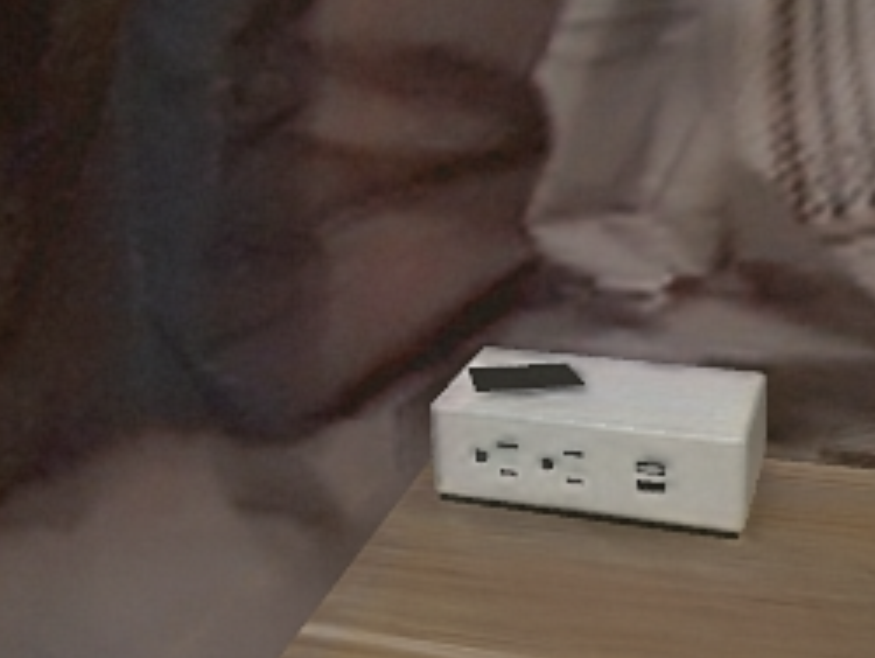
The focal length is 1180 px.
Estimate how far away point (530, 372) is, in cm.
54.9
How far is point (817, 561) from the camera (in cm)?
48.2
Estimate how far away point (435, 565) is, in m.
0.488
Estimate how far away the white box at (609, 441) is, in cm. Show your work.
Real size ≈ 14.6 cm
Edges: (431, 424), (762, 457)
Size in the image = √((762 − 431)² + (457 − 424)²) = 333 px
Distance = focal length × real size ÷ size in the image = 1180 × 14.6 ÷ 333 = 51.7 cm
